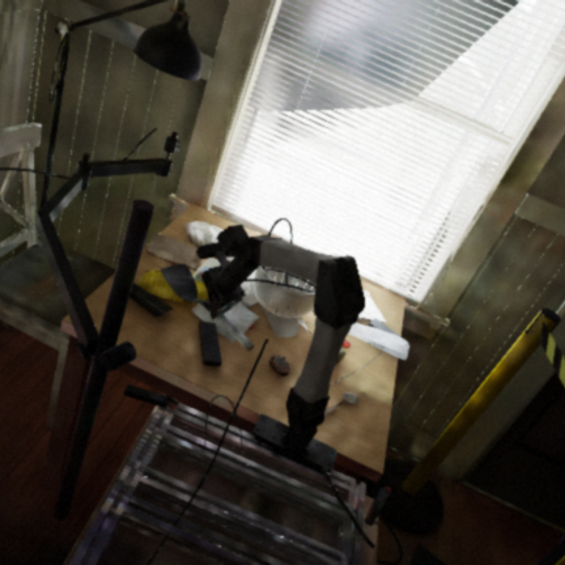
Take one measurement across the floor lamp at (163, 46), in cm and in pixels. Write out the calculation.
Actual size ≈ 19.1 cm
Edge pixels: (136, 54), (193, 38)
Size in the image = √((193 - 136)² + (54 - 38)²) = 59 px
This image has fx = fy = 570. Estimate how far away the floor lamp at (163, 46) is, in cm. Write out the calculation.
Distance = focal length × actual size / size in the image = 570 × 19.1 / 59 = 184.5 cm
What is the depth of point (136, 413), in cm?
227.0
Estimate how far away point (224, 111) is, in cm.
209.2
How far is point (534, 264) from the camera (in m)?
2.041
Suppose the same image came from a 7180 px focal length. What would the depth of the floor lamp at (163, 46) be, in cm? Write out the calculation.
Distance = focal length × actual size / size in the image = 7180 × 19.1 / 59 = 2324.4 cm
